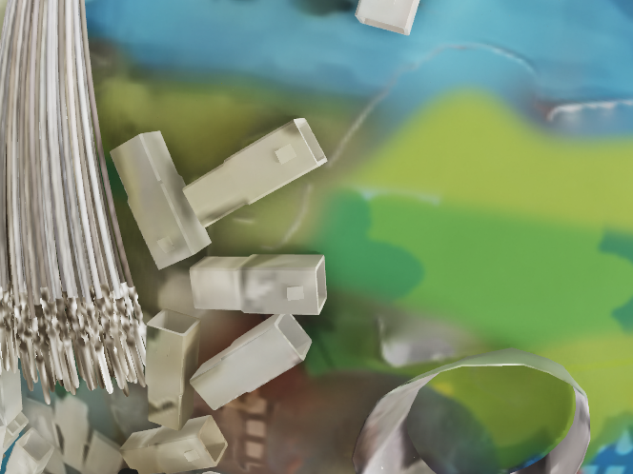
the loose white connector at pixel (279, 345) to the point at (306, 336) dist (metres) = 0.010
depth to the loose white connector at pixel (279, 345) (metres) = 0.103
3D dist the point at (271, 319) to the point at (27, 258) (metres) = 0.055
line length the point at (126, 286) to the point at (157, 369) (metres) = 0.020
viewer distance to the point at (306, 336) (metres) = 0.111
